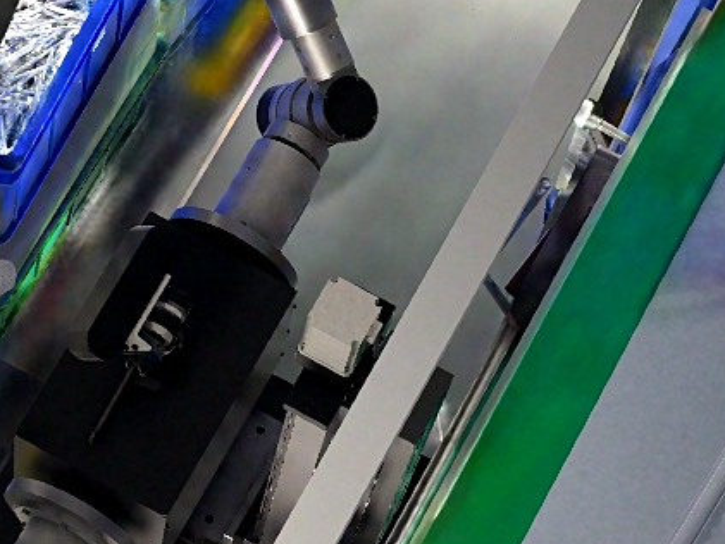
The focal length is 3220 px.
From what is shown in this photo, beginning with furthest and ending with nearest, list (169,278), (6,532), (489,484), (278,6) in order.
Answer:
(6,532)
(278,6)
(169,278)
(489,484)

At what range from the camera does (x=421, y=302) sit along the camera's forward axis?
223.6cm

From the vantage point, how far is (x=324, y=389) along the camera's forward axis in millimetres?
3044

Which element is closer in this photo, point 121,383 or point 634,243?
point 634,243

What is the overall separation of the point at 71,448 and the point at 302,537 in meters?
1.163

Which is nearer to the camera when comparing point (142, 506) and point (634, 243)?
point (634, 243)

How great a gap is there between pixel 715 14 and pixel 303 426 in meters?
0.617

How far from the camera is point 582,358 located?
302.7cm

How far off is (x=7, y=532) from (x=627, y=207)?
1075 mm

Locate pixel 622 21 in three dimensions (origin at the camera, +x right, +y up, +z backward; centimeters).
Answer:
(18.7, 18.1, -232.8)

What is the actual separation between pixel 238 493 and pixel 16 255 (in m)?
0.617

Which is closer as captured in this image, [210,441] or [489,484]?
[489,484]

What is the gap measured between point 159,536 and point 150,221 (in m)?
0.333

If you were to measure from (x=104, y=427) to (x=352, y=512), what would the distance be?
3.819 ft

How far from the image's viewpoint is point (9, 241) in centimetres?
392.5

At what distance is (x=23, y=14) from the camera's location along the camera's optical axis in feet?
12.728

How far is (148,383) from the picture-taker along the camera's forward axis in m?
3.329

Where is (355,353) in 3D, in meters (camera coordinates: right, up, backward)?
(-0.006, -0.076, -2.976)

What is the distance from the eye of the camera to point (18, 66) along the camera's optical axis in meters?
3.856

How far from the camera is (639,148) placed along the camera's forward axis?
3.217 meters

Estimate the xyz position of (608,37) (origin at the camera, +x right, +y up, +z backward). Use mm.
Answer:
(177, 169, -2323)

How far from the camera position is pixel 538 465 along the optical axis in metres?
2.963

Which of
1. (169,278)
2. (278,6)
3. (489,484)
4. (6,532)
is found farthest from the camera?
(6,532)
